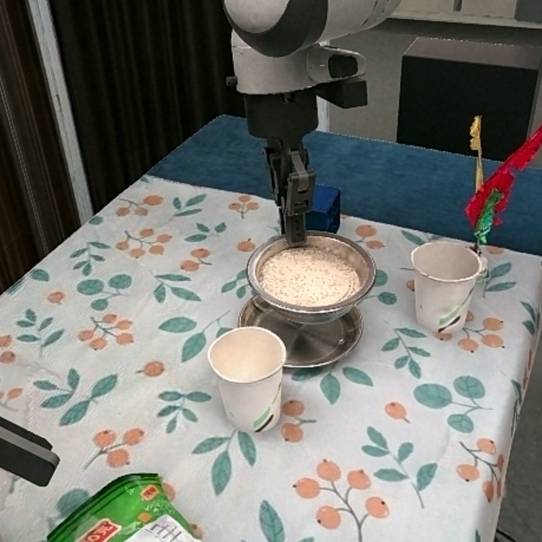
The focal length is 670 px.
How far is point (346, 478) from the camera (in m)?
0.59
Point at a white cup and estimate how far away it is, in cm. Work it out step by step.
Pixel: (448, 287)
Endpoints: (445, 241), (445, 332)
Apparent span = 332 - 241 = 91 px
Actual span ≈ 10.0 cm
Distance = focal length · actual span / apparent span = 670 · 10.0 / 91 = 73.6 cm
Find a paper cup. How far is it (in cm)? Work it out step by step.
Pixel: (241, 358)
Endpoints: (237, 328), (271, 427)
Apparent span = √((271 - 237)² + (427 - 328)²) = 105 px
Actual span ≈ 9.9 cm
Distance = focal length · actual span / apparent span = 670 · 9.9 / 105 = 63.2 cm
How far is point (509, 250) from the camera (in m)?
0.84
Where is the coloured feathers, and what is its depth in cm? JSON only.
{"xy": [480, 213], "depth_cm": 76.9}
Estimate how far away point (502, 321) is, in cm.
73.9
